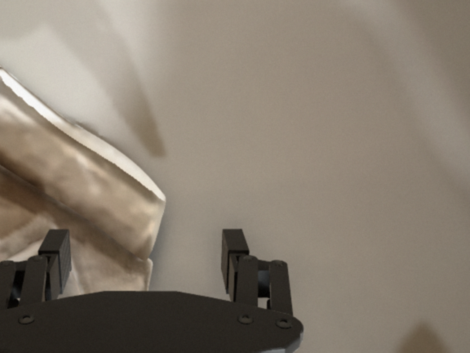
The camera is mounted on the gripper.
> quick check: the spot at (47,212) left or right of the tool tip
Left
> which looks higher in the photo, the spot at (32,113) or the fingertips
The spot at (32,113)
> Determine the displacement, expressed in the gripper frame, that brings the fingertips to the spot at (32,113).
Left: 59 millimetres, then up: 43 millimetres, then forward: 66 millimetres
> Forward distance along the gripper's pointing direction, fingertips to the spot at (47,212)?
27 millimetres
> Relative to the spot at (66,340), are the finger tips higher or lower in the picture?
Higher
